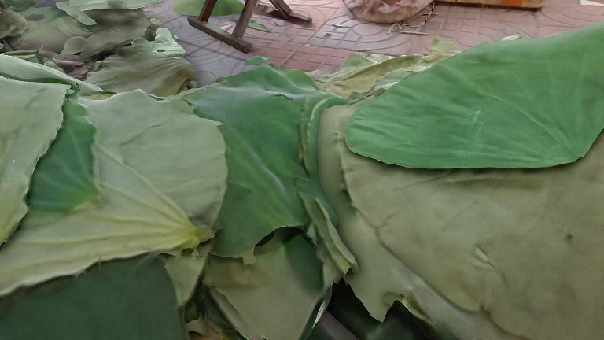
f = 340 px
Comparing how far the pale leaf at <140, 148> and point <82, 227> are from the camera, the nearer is point <82, 227>.
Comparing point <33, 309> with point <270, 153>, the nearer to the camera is point <33, 309>.
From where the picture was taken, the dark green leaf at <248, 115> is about 0.514 m away.
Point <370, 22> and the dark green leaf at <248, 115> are 0.794 m apart.
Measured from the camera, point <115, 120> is 0.450 m away.
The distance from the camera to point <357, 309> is 0.422 m.
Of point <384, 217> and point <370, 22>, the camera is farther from point <370, 22>.
